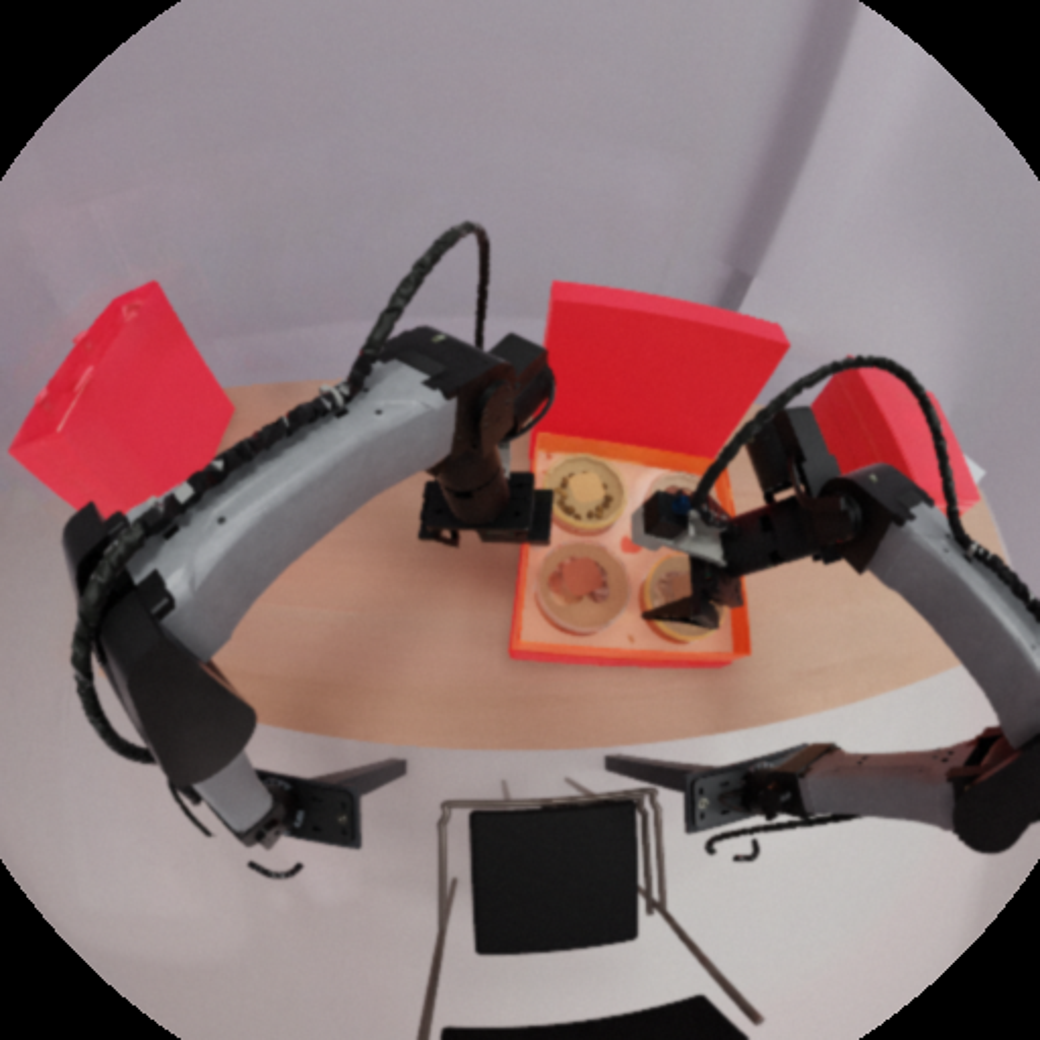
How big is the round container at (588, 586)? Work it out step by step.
True size ≈ 11.4 cm
Edges: (534, 587), (631, 587)
Apparent size = 631 - 534 = 97 px
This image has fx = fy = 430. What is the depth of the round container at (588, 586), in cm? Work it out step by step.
Depth = focal length * true size / apparent size = 430 * 11.4 / 97 = 50.5 cm
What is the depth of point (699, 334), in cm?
42.1
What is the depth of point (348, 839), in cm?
37.9
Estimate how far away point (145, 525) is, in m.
0.11
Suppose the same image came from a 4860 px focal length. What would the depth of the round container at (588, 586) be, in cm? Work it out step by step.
Depth = focal length * true size / apparent size = 4860 * 11.4 / 97 = 571.2 cm
